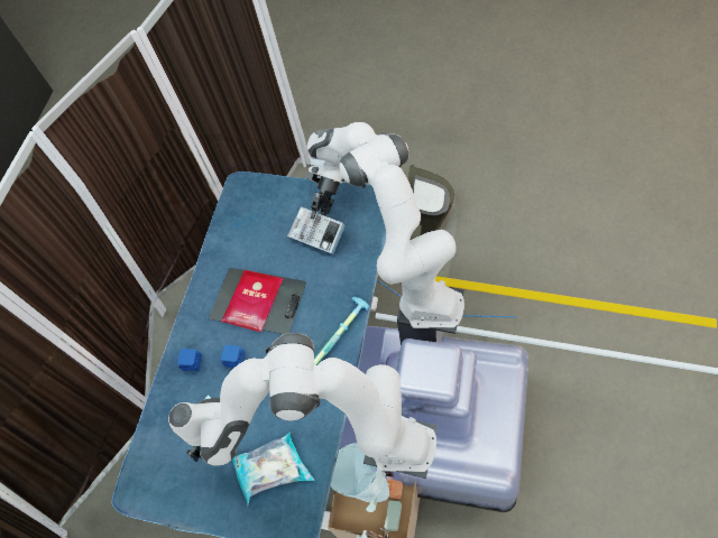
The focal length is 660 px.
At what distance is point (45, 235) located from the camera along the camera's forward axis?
2.101 meters

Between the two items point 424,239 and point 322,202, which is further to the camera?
point 322,202

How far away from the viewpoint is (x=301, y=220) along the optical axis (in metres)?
2.504

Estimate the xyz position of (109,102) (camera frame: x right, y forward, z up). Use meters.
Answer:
(-0.818, 2.162, 0.546)

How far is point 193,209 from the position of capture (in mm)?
2894

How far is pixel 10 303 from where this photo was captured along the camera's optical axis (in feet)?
6.501

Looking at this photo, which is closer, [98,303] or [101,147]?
[101,147]

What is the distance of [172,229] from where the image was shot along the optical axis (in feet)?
9.574

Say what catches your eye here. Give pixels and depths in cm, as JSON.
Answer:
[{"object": "black clipboard", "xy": [290, 306], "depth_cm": 240.7}, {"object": "red certificate folder", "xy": [256, 286], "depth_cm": 245.6}, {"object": "toy hand pump", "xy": [334, 337], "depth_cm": 229.9}, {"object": "white cardboard box", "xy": [302, 229], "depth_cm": 249.9}]

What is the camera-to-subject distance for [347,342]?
2.316m

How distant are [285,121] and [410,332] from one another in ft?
4.629

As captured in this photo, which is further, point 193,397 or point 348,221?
point 348,221

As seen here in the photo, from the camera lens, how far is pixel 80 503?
277.6cm

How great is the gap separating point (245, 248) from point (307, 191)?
34.6cm

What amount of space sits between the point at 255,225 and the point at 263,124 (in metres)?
0.702

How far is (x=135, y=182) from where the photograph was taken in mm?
2490

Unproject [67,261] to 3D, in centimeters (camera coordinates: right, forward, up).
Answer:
(-99.2, 224.5, 2.5)

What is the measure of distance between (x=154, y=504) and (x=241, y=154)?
1556 mm
